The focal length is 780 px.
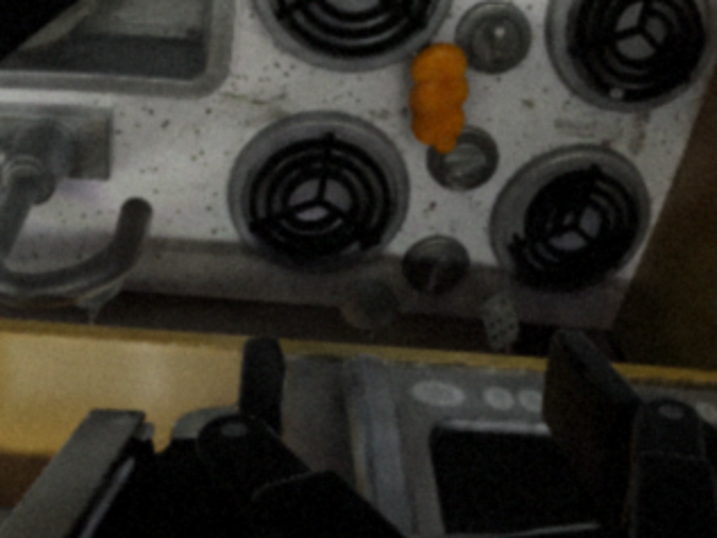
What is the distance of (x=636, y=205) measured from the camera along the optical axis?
59.9 cm

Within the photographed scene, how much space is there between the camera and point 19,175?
459mm

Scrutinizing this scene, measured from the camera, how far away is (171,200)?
569 millimetres

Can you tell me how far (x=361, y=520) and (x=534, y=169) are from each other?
1.674ft

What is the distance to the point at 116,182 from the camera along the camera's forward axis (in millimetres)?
555

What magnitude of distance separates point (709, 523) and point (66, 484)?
0.084 meters

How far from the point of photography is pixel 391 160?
0.554 m

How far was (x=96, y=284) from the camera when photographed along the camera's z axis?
38.1 cm

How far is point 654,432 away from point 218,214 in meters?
0.490

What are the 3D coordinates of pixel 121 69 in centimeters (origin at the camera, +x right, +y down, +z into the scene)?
(-16.3, -14.1, 51.3)

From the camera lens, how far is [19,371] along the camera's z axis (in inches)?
13.19

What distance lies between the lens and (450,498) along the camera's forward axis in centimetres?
30.0

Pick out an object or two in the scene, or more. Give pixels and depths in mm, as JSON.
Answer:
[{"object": "tap spout", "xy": [89, 278], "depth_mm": 379}]

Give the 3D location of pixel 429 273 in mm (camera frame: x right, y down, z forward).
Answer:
(56, 3, 613)

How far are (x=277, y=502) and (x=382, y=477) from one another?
16.3 centimetres
